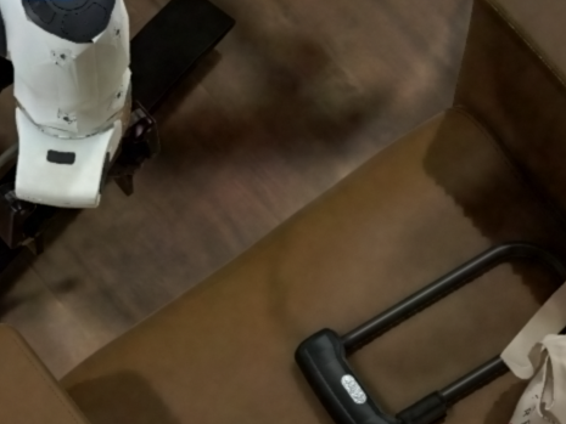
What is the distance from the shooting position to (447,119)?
3.056 m

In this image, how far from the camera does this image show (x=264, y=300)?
2947 millimetres

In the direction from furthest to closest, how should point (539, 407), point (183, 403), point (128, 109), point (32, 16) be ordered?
point (183, 403), point (539, 407), point (128, 109), point (32, 16)

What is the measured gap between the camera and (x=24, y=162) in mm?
2225

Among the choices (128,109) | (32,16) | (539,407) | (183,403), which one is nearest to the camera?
(32,16)

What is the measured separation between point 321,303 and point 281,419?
12.7 centimetres

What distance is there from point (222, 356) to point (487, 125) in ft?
1.230

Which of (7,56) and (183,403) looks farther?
(183,403)

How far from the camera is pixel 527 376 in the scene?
108.74 inches

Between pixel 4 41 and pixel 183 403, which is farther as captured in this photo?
pixel 183 403

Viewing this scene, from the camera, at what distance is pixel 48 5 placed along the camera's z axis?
2.119 meters

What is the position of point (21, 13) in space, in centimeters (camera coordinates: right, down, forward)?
(-18.8, -14.3, 212.4)

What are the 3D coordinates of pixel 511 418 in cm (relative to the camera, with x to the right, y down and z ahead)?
(22.1, 20.0, 287.0)

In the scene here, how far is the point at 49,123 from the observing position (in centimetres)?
221.4

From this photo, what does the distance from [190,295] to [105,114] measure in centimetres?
79.9

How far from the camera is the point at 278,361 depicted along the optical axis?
2911 mm

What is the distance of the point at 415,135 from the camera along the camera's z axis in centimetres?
306.1

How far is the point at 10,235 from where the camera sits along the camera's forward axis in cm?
234.0

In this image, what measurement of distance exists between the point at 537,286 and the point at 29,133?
0.869m

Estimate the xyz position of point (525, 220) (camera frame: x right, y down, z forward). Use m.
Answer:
(0.244, 0.009, 2.994)

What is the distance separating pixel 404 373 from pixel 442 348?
4.7cm

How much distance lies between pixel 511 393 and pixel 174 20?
31.12 inches

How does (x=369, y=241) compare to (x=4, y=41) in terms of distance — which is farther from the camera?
(x=369, y=241)
